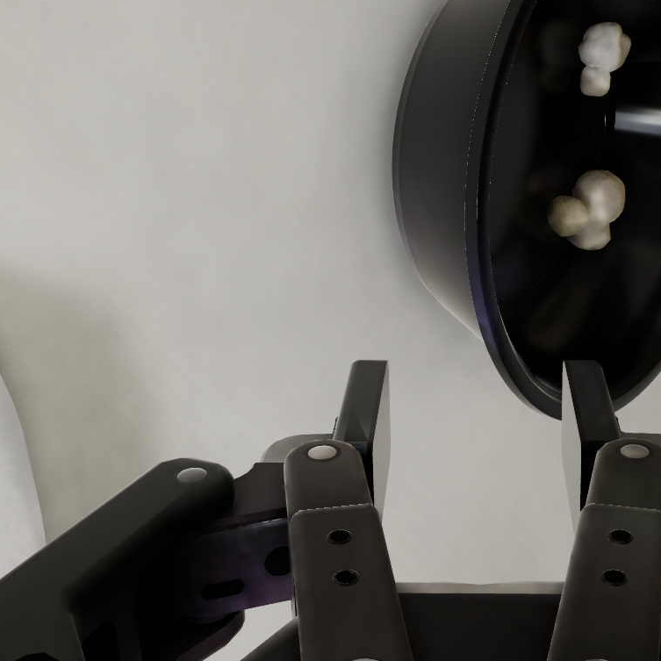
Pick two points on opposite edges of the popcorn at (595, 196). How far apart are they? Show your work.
Physical size ~ 3.1 cm
Opposite edges: (567, 239), (612, 173)
Apparent size = sqrt((612 - 567)**2 + (239 - 173)**2) = 80 px
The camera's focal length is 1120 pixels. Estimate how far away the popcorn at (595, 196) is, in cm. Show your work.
Distance = focal length * physical size / apparent size = 1120 * 3.1 / 80 = 43.4 cm
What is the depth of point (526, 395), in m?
0.35
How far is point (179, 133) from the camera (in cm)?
29.4
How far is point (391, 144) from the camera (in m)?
0.36
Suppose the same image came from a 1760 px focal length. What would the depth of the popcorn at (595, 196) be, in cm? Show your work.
Distance = focal length * physical size / apparent size = 1760 * 3.1 / 80 = 68.2 cm
